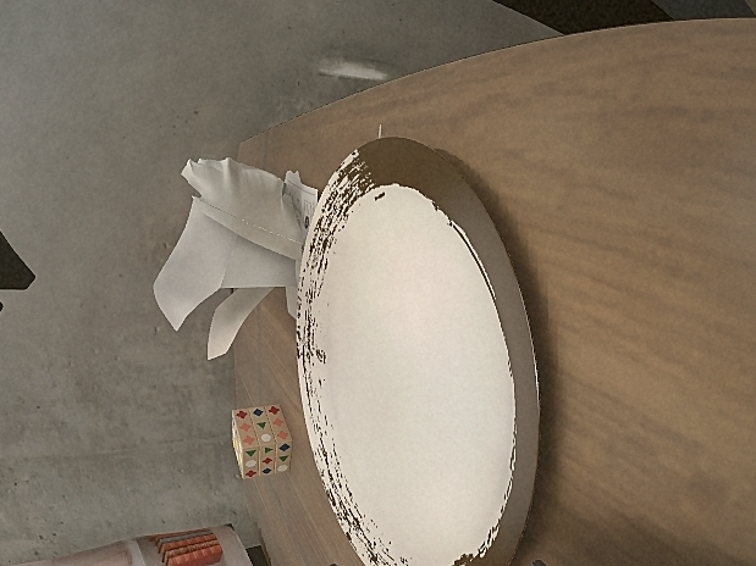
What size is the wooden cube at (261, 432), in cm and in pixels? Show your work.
Physical size: about 7.7 cm
Opposite edges: (257, 407), (268, 475)
Apparent size = sqrt((268 - 257)^2 + (475 - 407)^2) = 69 px
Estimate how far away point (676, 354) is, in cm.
11.1
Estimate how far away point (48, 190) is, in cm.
53.3
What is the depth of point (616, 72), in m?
0.112
